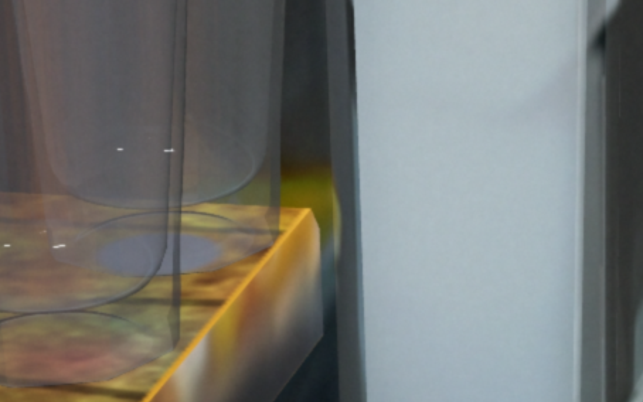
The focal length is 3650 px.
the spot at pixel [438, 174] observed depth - 692mm
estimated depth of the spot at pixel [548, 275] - 692mm
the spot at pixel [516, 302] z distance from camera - 696mm
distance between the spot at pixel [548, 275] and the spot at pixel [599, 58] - 43mm
